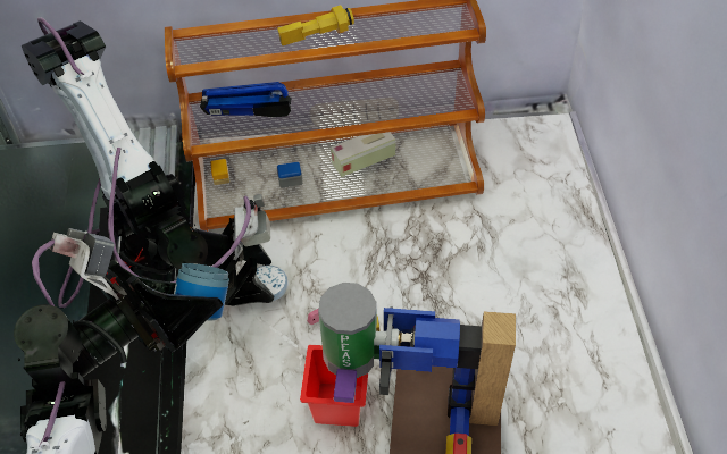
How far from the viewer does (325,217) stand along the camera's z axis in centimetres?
152.1

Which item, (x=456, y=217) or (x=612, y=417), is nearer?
(x=612, y=417)

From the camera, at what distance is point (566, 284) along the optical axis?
1.425 metres

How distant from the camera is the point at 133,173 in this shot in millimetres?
1236

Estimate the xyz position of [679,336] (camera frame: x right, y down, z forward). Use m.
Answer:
(0.450, 0.156, 1.252)

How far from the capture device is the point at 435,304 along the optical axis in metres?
1.406

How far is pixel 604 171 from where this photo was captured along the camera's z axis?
1.522 meters

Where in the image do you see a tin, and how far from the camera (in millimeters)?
(340, 327), 1066 millimeters

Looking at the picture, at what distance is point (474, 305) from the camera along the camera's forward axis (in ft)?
4.602

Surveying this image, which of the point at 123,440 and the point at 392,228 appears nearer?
the point at 123,440

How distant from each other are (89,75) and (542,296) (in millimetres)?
764

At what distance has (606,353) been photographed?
134.5 centimetres

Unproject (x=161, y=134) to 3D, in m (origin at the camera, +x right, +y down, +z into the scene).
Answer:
(-0.380, -0.174, 1.656)

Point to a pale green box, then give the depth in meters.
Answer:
(376, 149), 1.538 meters

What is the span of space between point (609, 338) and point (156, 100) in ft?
2.952

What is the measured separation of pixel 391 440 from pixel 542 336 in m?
0.299

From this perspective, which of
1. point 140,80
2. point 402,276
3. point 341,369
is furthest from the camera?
point 140,80

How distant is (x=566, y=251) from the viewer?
1.465 metres

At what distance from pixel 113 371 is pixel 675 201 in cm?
85.9
